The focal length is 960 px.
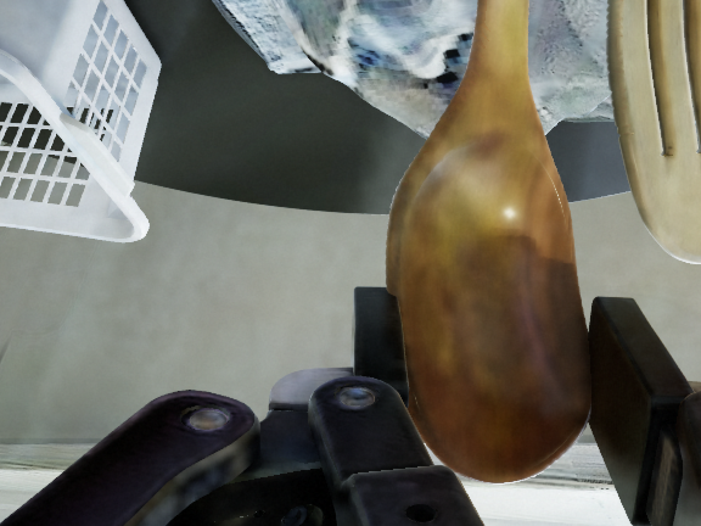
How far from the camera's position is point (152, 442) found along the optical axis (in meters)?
0.111

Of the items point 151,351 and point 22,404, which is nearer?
point 151,351

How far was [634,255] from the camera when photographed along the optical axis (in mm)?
969

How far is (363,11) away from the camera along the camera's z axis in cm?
51.5

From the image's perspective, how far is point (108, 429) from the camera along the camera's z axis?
4.704ft

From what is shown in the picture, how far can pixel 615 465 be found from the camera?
14.8cm

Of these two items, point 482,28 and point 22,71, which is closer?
point 482,28

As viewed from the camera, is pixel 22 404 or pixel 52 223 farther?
pixel 22 404

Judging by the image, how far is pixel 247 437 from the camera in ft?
0.376

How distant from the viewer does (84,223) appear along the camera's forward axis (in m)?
0.651

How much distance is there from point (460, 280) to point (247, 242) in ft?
4.199

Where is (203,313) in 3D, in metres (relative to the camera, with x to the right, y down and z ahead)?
(-0.216, 0.074, 1.421)

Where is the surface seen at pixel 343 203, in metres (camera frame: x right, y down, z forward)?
(-0.005, -0.047, 0.763)

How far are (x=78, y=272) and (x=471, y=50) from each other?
166.1 centimetres

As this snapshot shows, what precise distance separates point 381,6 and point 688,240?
332mm

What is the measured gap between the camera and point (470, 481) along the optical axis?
943 millimetres

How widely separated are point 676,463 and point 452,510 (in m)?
0.045
